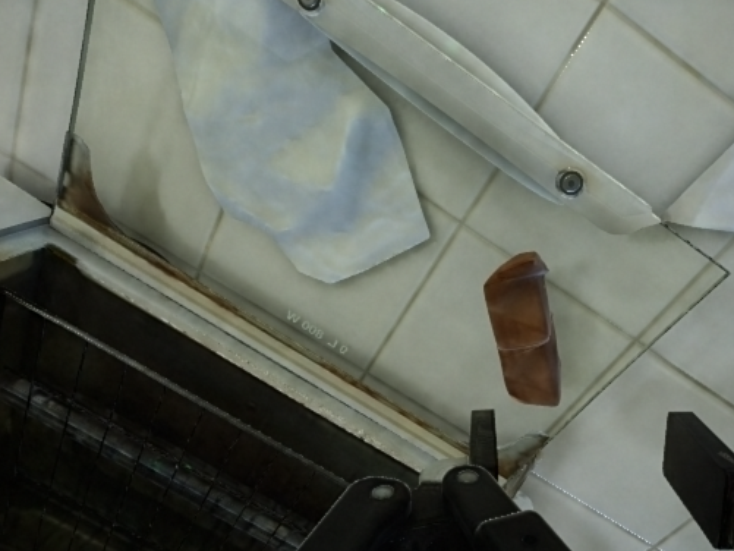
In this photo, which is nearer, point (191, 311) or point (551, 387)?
point (551, 387)

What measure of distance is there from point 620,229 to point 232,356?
205 mm

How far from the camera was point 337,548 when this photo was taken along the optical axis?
91 mm

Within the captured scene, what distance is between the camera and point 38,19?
0.300m

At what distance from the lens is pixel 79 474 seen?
373mm

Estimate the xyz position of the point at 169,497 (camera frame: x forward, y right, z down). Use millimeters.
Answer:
(358, -124, 149)

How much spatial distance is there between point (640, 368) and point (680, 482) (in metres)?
0.143

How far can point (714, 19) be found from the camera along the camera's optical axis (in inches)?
7.86

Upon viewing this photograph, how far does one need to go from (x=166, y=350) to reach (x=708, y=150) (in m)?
0.289

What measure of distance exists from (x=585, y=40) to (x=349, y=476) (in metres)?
0.254

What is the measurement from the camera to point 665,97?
0.214 meters

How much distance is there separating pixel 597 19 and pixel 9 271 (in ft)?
0.962

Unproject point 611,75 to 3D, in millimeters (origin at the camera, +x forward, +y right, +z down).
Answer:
(219, 107, -84)

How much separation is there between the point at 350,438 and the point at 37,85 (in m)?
0.241

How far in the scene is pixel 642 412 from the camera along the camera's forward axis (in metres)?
0.266

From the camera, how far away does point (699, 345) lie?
242 mm

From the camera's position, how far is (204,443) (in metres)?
0.328

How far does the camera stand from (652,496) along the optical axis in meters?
0.282

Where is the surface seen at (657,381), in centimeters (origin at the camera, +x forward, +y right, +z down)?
(25.7, 16.0, 5.9)
